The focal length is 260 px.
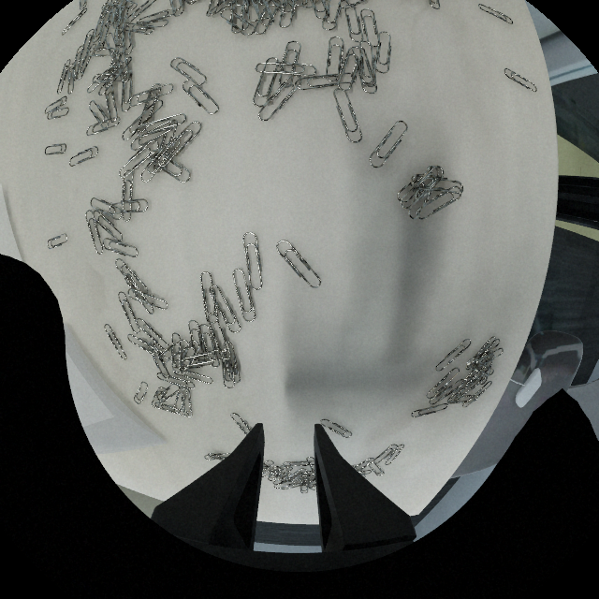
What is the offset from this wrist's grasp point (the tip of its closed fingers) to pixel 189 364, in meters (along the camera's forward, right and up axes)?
(0.022, -0.061, 0.029)

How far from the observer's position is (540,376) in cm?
42.2

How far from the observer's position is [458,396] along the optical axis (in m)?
0.146

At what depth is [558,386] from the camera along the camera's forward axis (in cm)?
44.5

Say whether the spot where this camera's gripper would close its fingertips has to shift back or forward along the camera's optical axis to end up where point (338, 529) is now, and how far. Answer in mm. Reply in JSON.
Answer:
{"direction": "back", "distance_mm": 71}

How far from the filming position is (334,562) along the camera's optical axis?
0.037 meters

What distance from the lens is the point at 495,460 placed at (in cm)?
56.3

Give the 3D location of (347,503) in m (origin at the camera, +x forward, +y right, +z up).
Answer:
(0.057, 0.014, -0.058)

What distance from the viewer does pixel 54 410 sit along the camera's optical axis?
0.033 ft

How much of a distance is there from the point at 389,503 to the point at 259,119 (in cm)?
15.0

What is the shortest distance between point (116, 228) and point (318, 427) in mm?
149

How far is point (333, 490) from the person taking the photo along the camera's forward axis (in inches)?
2.50

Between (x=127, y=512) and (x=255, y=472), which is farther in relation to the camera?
(x=255, y=472)

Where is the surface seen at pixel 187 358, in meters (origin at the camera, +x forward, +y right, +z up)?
(0.143, -0.067, -0.036)

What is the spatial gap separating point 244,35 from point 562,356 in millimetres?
841

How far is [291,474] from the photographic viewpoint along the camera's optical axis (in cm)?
18.4

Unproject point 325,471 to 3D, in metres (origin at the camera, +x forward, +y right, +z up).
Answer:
(0.076, 0.009, -0.060)

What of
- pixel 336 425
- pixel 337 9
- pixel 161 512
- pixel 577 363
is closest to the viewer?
pixel 161 512

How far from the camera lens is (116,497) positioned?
0.009 m

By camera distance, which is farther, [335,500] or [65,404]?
[335,500]

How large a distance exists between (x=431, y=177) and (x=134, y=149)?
5.80 inches

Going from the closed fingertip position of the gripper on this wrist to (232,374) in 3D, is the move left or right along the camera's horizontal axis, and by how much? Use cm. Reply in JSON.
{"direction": "left", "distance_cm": 3.4}

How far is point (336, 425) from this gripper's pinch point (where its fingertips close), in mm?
50

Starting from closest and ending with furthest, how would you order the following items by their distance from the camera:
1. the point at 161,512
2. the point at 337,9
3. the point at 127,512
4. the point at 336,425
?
the point at 127,512, the point at 161,512, the point at 337,9, the point at 336,425

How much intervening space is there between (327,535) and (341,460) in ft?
0.135

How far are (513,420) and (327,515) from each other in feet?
2.460
